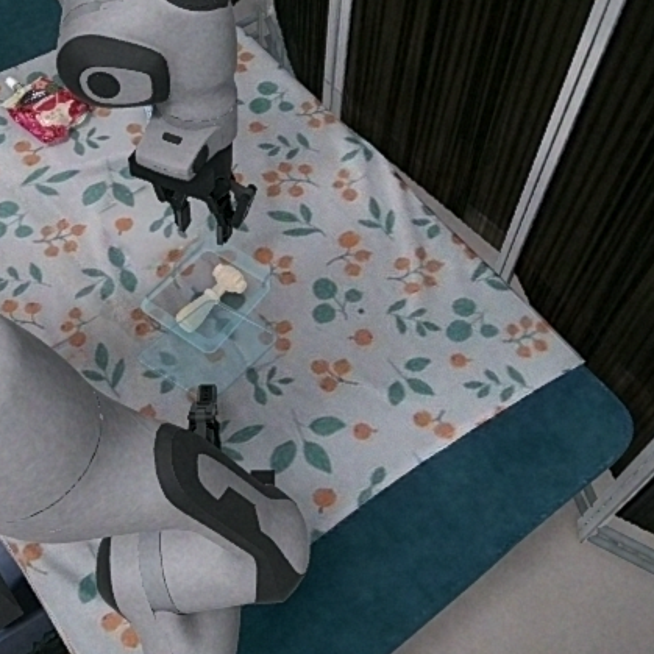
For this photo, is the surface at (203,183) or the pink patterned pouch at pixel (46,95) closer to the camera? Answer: surface at (203,183)
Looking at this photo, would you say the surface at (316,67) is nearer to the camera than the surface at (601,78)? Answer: No
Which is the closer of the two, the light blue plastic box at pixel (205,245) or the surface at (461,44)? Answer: light blue plastic box at pixel (205,245)
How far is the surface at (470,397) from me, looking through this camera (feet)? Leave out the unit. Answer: 3.8
